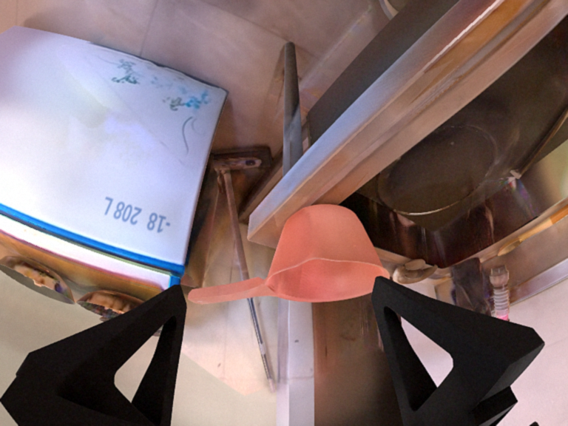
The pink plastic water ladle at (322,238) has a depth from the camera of 263 mm.
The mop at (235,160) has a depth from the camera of 1228 mm.
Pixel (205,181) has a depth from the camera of 1123 mm.
